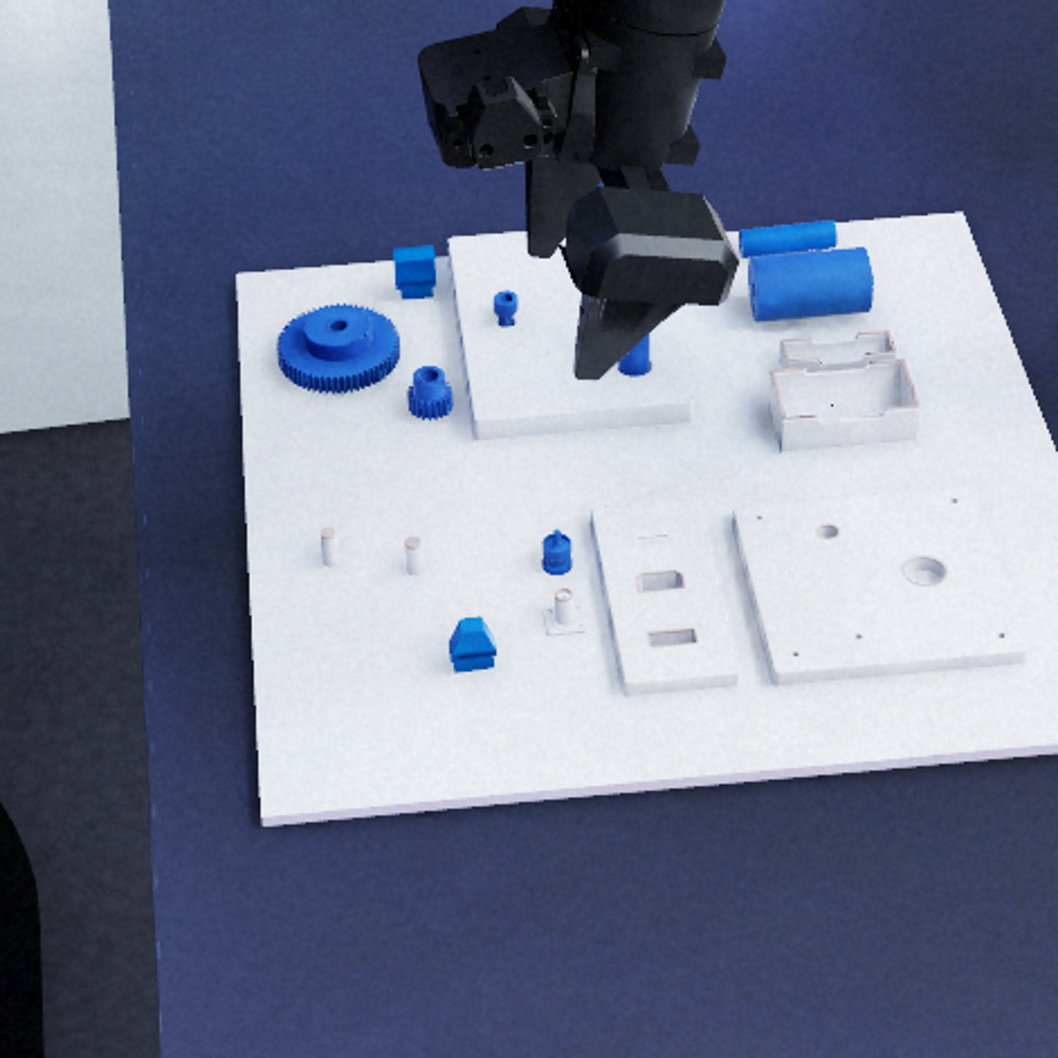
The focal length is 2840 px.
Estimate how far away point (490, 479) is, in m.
1.347
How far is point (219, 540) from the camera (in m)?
1.333
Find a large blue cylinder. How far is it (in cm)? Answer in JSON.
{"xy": [794, 290], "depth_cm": 140.8}
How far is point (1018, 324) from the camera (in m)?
1.428
